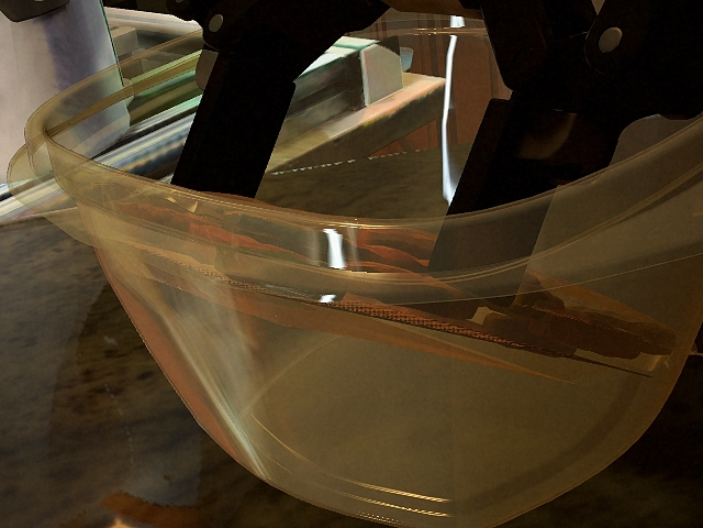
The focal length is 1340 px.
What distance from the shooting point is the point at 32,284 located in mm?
444

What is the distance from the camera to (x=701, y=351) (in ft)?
1.17

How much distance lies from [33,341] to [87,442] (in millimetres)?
67

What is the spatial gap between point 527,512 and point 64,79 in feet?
1.69

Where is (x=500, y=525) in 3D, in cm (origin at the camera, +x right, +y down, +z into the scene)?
(3.3, 5.8, 29.8)

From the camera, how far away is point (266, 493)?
0.32 meters

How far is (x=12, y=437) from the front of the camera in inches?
14.04

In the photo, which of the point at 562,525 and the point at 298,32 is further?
the point at 298,32

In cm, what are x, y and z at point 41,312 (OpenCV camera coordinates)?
(-9.8, 1.5, 42.4)

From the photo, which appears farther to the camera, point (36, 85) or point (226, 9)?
point (36, 85)

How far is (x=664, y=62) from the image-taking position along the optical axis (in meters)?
0.24

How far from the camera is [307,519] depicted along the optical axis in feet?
1.01

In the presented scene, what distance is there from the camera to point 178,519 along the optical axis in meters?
0.31

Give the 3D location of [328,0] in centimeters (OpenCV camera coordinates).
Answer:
(-0.5, -6.4, 32.6)

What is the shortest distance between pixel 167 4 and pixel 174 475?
120 mm

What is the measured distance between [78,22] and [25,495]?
47.7 cm

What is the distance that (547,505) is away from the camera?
0.30 m

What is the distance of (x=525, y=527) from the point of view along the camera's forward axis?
11.68 inches

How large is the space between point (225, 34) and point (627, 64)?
0.391ft

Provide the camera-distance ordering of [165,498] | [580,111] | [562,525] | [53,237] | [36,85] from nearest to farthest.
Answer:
1. [580,111]
2. [562,525]
3. [165,498]
4. [53,237]
5. [36,85]

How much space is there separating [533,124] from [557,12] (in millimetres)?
29

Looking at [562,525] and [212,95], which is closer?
[562,525]

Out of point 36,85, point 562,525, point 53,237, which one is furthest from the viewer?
point 36,85
